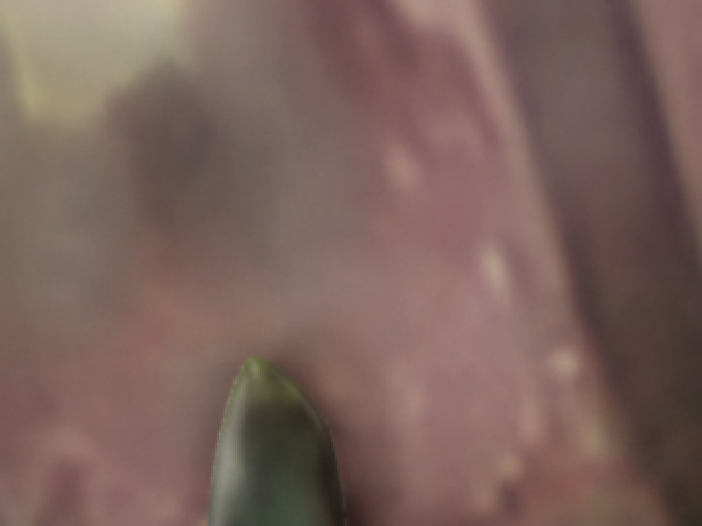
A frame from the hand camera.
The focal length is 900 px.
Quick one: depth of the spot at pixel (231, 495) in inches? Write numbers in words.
six inches

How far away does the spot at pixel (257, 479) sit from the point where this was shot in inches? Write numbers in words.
six inches

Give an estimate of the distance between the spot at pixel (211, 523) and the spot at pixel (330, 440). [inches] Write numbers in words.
one inch

